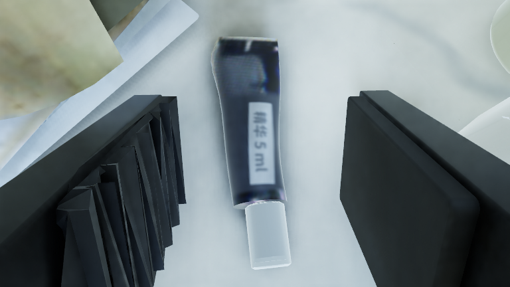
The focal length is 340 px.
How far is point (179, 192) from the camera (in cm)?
8.4
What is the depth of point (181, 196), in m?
0.09
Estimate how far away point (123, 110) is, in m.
0.07
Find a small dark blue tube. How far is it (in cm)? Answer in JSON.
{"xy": [250, 96], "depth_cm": 12.1}
